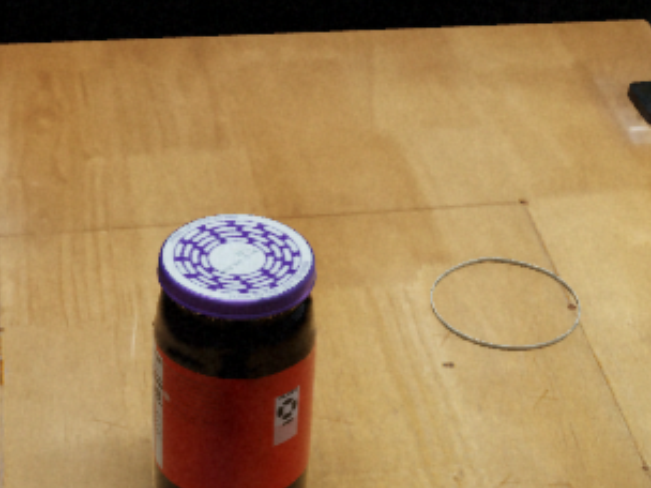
Operator: Depth to the jar at pixel (208, 448), please.
Robot: 72.9 cm, roughly.
Operator: Which of these is closer to the viewer: pixel (470, 322) or pixel (39, 103)?
Robot: Pixel (470, 322).
Operator: how far is it the jar at pixel (208, 448) to pixel (307, 424)
Robot: I'd say 4.7 cm.
Operator: depth of pixel (532, 174)
Robot: It's 103.1 cm away.
Operator: Is pixel (307, 424) further away from the camera than pixel (95, 262)?
Robot: no
Operator: From the camera, how far is pixel (356, 305)?
Robot: It's about 91.4 cm away.
